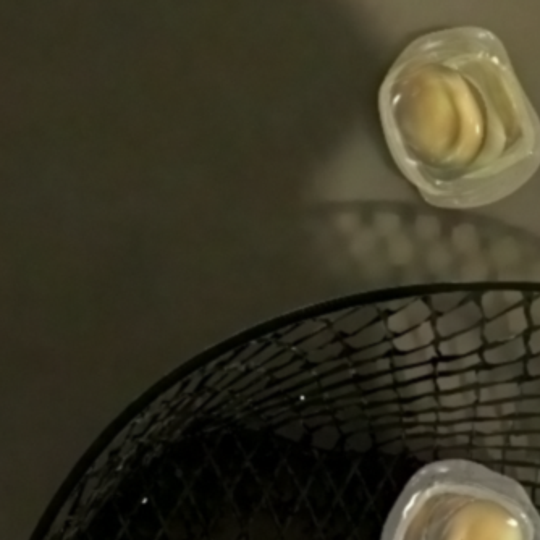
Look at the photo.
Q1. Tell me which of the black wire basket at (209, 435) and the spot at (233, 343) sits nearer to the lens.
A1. The spot at (233, 343).

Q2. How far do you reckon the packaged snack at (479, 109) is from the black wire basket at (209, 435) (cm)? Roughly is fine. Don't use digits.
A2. Eleven centimetres.

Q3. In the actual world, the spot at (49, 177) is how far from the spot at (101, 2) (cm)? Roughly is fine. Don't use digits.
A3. Five centimetres.

